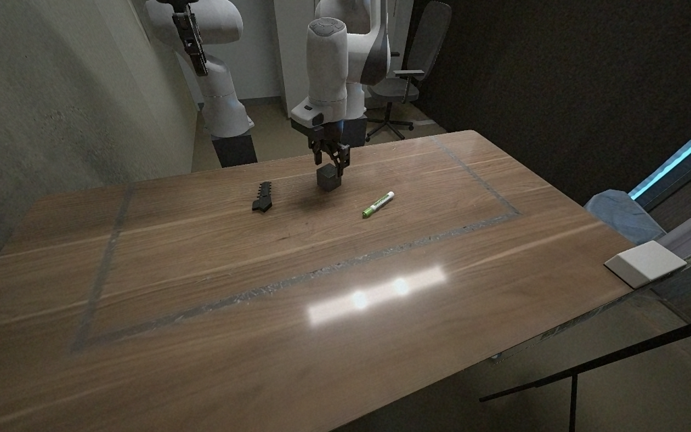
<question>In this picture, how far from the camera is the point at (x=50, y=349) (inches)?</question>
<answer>About 16.7 in.</answer>
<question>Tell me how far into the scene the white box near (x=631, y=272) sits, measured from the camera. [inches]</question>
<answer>I'd say 21.6 in.</answer>
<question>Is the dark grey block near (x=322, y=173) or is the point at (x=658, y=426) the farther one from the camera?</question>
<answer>The point at (x=658, y=426) is more distant.</answer>
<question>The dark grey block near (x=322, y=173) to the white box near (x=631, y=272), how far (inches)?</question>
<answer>About 29.9 in apart.</answer>
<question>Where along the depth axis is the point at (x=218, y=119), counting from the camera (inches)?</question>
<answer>Close to 34.9 in.</answer>
